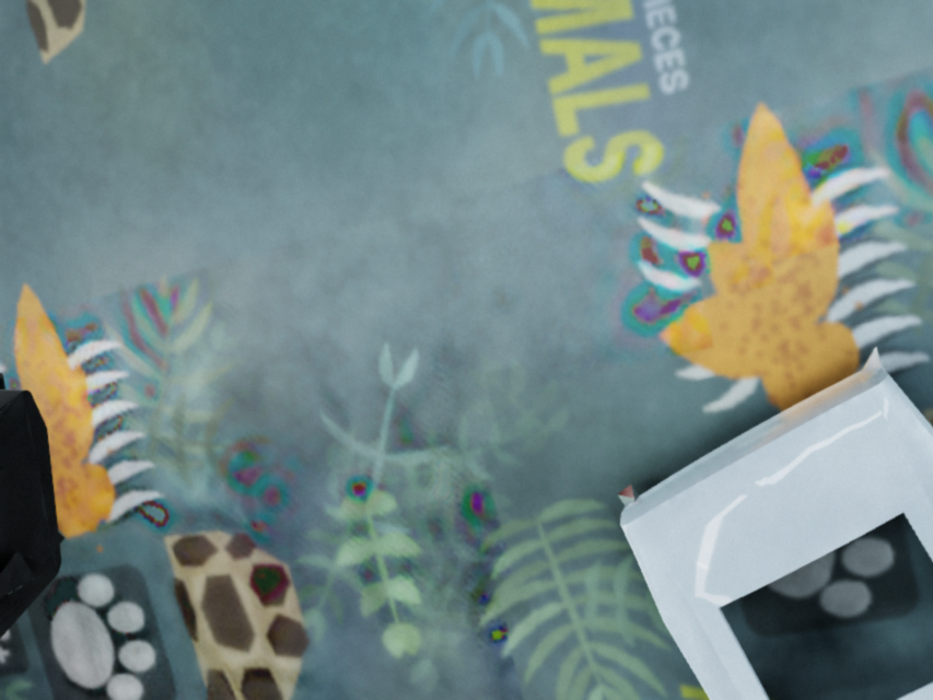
Input: With depth held fixed, what translation aligns the gripper with the spot at pixel column 376, row 133 in inches? Return JSON. Use signs: + is right and up.
Output: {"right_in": -1.4, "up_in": 0.4}
Input: The spot at pixel column 312, row 499 closer than 10 inches to the fingertips? Return JSON.
Output: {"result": true}
Input: How far should I advance the hand so its fingertips are level with the spot at pixel column 376, row 133 in inches? Return JSON.
Output: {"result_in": 4.3}
